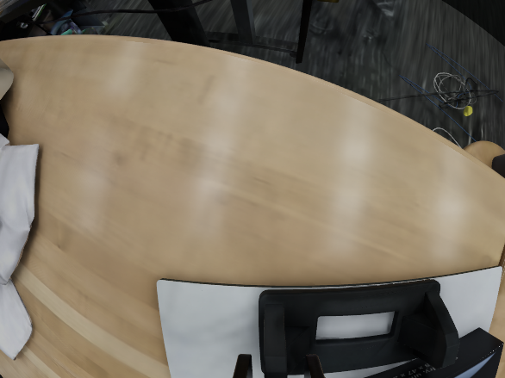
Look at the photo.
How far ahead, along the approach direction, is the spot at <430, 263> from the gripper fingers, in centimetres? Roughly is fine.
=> 5 cm
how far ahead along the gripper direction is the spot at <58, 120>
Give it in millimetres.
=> 48 mm
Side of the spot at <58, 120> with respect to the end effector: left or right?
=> left
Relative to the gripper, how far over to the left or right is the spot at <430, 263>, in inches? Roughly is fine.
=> right: 5 in
